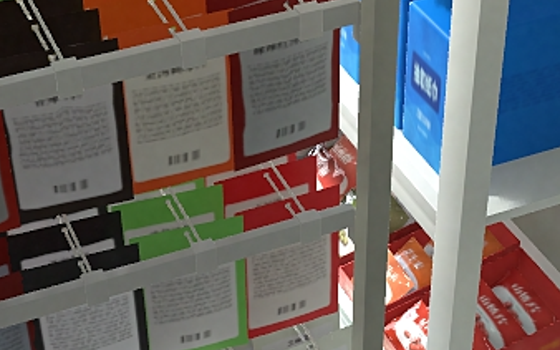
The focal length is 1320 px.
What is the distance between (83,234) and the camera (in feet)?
5.430

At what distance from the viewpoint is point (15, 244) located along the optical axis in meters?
1.628

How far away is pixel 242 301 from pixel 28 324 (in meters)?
0.284

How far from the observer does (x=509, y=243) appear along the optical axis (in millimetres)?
2361

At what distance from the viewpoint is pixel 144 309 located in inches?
65.70

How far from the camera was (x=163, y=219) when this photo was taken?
1.696 metres

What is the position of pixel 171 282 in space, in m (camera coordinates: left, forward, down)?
(0.137, 1.664, 0.136)

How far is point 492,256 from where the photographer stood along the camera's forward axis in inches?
91.24

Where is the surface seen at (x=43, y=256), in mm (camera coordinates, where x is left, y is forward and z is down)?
(296, 1651, 102)

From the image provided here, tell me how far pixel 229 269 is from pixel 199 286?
4.3 cm

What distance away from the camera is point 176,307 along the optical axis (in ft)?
5.534

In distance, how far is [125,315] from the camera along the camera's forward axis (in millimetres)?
1656

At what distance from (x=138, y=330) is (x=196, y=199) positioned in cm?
18.3

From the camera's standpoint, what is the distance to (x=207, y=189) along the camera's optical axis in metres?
1.693

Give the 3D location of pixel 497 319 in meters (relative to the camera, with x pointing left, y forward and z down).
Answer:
(-0.366, 2.230, 0.243)
